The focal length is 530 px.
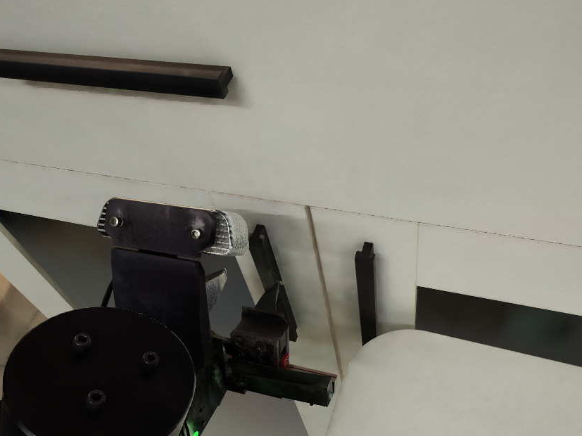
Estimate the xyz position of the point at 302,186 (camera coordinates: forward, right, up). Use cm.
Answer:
(32.4, 0.7, 1.9)

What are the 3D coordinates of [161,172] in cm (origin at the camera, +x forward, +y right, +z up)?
(36.0, -8.6, 3.0)

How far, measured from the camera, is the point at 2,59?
301 mm

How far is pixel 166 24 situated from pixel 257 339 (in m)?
0.165

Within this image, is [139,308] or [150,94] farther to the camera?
[150,94]

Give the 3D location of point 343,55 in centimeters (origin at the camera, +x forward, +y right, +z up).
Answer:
(24.3, 2.4, 7.3)

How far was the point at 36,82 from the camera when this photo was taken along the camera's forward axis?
329 millimetres

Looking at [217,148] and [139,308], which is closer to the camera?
[139,308]

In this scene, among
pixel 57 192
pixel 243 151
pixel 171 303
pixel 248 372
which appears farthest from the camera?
pixel 57 192

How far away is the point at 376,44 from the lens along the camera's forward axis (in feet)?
0.764

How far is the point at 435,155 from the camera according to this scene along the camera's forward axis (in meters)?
0.270

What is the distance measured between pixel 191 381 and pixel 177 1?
0.170 m

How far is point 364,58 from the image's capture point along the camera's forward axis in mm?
240

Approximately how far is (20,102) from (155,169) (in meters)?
0.093

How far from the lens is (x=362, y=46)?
0.236 m

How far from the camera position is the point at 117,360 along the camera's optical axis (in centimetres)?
18.4

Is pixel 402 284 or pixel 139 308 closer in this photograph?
pixel 139 308

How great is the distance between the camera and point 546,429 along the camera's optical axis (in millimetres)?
336

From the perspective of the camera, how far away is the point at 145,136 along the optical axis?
1.101 feet

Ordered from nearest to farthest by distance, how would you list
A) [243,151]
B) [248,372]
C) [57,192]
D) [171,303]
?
[171,303] → [248,372] → [243,151] → [57,192]

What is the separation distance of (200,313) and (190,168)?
11.8 centimetres

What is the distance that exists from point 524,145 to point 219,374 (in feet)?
0.631

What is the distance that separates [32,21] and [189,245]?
151mm
